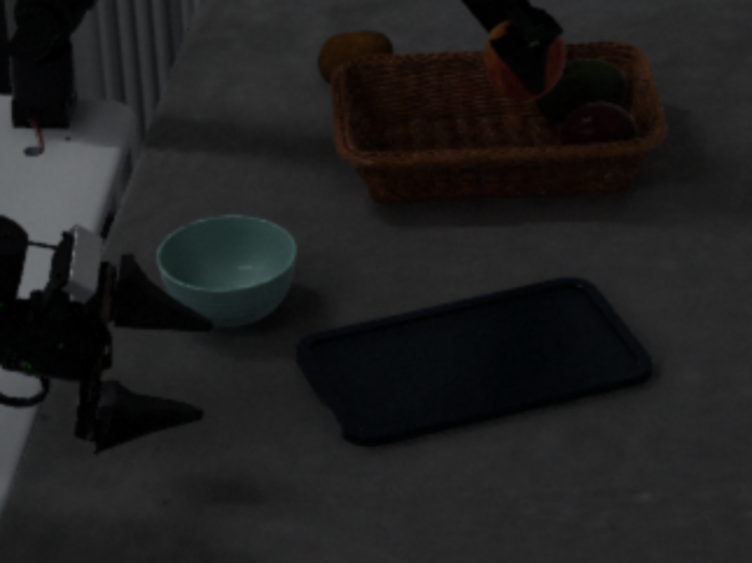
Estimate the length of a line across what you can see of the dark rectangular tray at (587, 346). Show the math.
Actual size ≈ 27.4 cm
Edge pixels: (317, 396), (628, 326)
Apparent size = √((628 - 317)² + (396 - 326)²) = 319 px
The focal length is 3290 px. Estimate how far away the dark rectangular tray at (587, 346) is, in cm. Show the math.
Depth = focal length · actual size / apparent size = 3290 · 27.4 / 319 = 282.6 cm
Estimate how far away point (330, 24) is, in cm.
330.3
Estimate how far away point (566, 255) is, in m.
2.891
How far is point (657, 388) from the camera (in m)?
2.702
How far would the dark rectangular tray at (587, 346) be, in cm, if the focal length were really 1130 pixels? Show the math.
Depth = focal length · actual size / apparent size = 1130 · 27.4 / 319 = 97.1 cm
